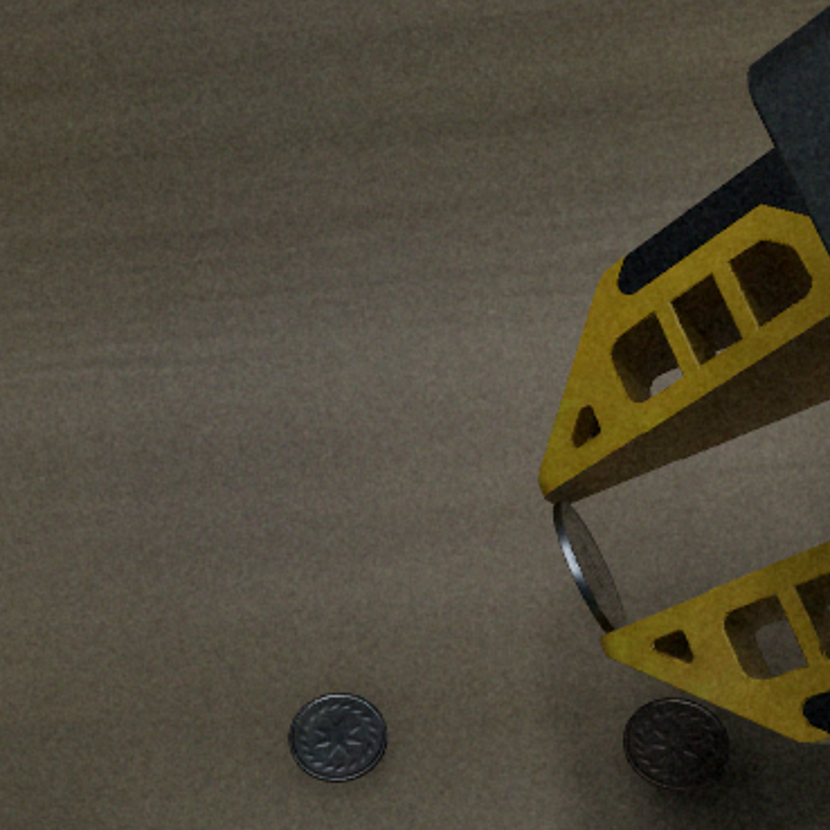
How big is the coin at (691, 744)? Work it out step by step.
True span ≈ 2.4 cm
Endpoints: (623, 744), (731, 744)
Span in pixels = 731 - 623 = 108 px
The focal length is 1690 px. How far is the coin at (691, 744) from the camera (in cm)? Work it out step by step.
Depth = focal length × true span / span in pixels = 1690 × 2.4 / 108 = 37.6 cm
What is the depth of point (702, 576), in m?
0.426
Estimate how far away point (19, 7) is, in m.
0.615
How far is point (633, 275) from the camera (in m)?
0.257
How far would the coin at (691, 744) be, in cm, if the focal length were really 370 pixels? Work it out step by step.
Depth = focal length × true span / span in pixels = 370 × 2.4 / 108 = 8.2 cm
